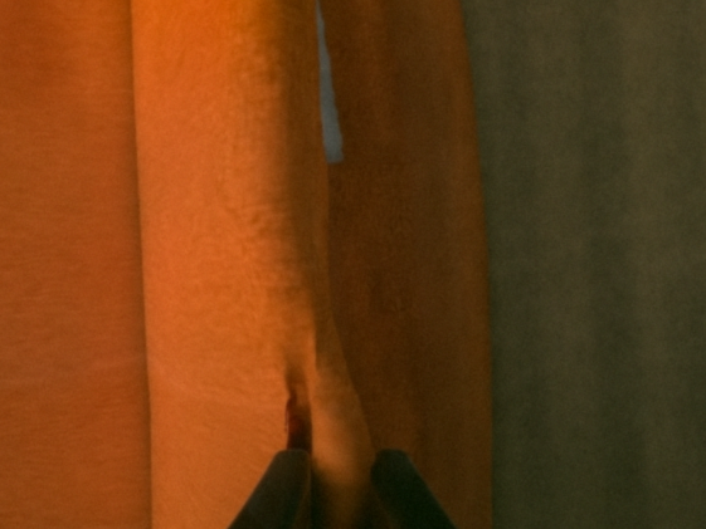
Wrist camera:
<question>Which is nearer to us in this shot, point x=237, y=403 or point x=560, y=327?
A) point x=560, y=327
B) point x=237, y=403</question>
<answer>B) point x=237, y=403</answer>
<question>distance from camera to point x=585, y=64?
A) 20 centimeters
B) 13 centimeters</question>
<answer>A) 20 centimeters</answer>
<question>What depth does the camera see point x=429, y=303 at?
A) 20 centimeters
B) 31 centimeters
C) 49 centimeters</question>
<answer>A) 20 centimeters</answer>
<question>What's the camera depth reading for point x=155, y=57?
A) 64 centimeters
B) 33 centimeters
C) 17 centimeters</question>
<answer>C) 17 centimeters</answer>
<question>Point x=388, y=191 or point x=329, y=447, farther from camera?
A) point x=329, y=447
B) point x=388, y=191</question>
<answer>B) point x=388, y=191</answer>
